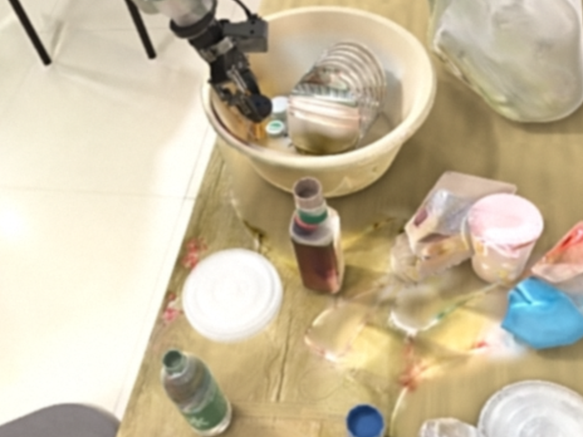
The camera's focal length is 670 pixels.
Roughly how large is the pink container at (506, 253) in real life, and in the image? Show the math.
Actual span ≈ 12.3 cm
Edges: (505, 193), (505, 283)
Span in the image = 283 - 193 = 90 px
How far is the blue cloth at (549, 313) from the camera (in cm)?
83.2
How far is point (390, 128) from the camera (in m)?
1.08
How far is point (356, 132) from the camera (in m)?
1.03
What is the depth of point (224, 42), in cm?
90.1
